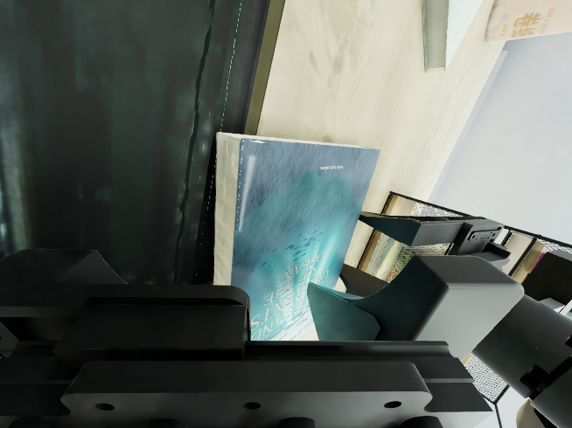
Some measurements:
[request] How far does the spot at column 333, row 44 lie from the point of view of this shot?
[A] 9.6 in
[B] 36.7 in
[C] 4.9 in
[D] 18.8 in
[reply] C
[request] Can you tell how far the spot at column 341, row 296 is from the camera?
[A] 4.0 in
[B] 18.4 in
[C] 6.7 in
[D] 11.1 in
[reply] A
[request] Depth order question: does the spot at column 165, row 63 come after the spot at column 559, row 57 going away from the camera?
[A] Yes
[B] No
[reply] B
[request] The spot at column 545, row 366 is less than 3.4 in from camera, true?
[A] No
[B] Yes
[reply] A
[request] distance from the spot at column 333, row 44 to the spot at column 268, row 114?
[A] 4.9 in
[B] 1.5 in
[C] 2.7 in
[reply] C
[request] Taking depth into account, what's the distance between the spot at column 341, row 296 and the spot at column 165, row 63?
[A] 4.9 in
[B] 9.4 in
[reply] A
